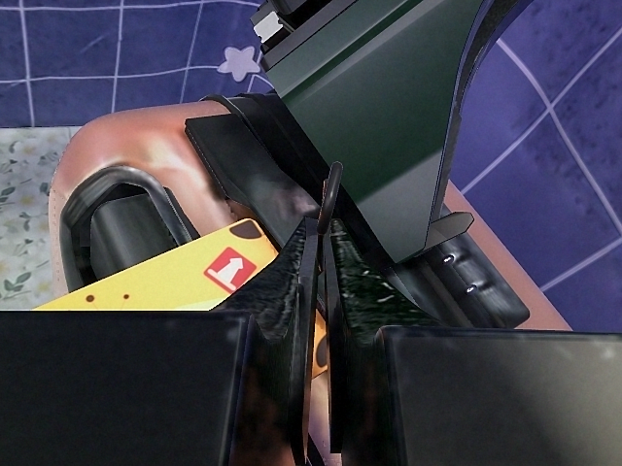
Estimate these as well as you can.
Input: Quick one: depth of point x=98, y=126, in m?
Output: approx. 0.214 meters
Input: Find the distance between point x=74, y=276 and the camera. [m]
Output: approx. 0.214 meters
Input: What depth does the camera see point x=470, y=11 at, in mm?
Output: approx. 149 millimeters
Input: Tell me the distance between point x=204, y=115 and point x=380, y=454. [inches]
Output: approx. 8.5 inches
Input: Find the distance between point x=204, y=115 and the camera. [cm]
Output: approx. 23.5 centimeters
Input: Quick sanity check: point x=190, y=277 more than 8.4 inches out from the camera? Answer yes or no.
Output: no
